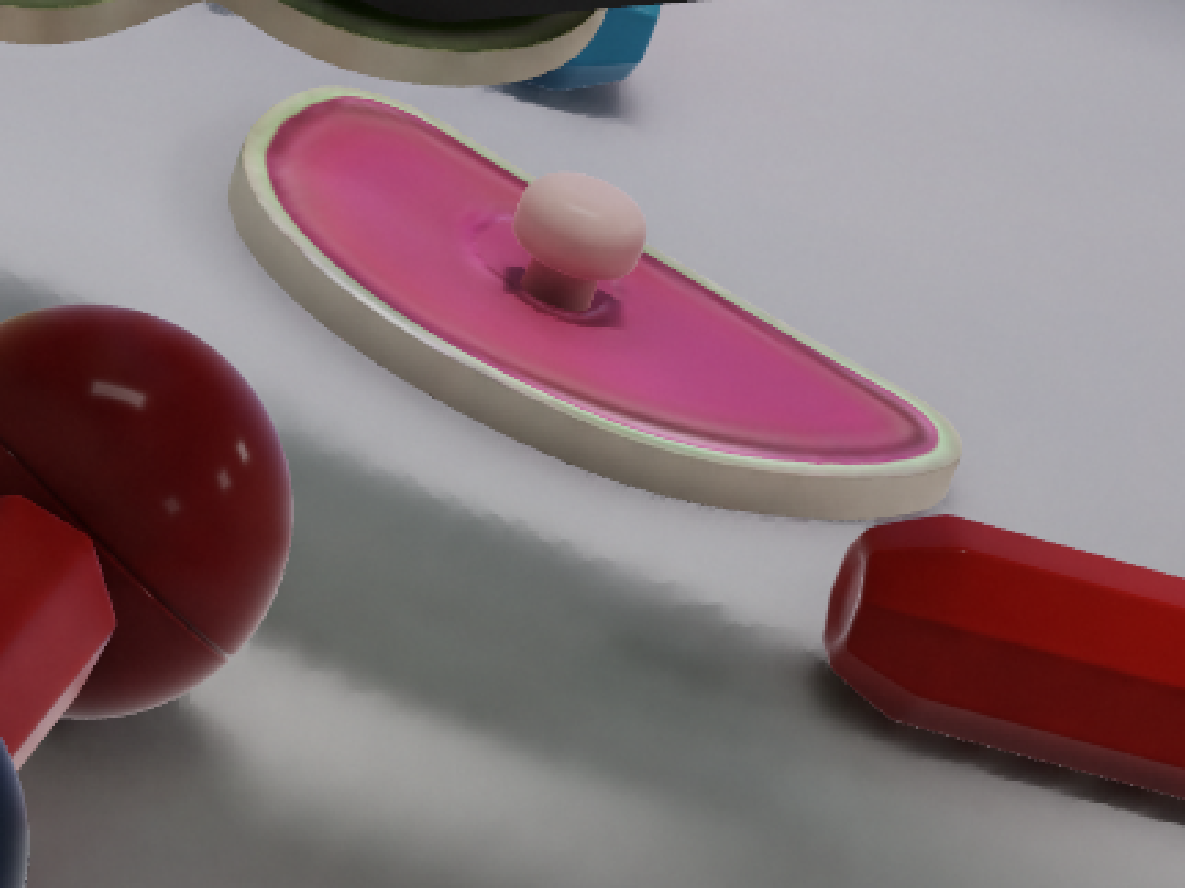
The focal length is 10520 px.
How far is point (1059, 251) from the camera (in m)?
1.092
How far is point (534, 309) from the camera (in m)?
1.015
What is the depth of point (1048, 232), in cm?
109.6
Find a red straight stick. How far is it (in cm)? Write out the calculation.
Location: (900, 625)
Opposite edges: (1080, 769), (1136, 566)
Apparent size = √((1136 - 1080)² + (769 - 566)²) = 211 px
Real size ≈ 1.9 cm
Distance from the camera = focal length · real size / apparent size = 10520 · 1.9 / 211 = 94.7 cm
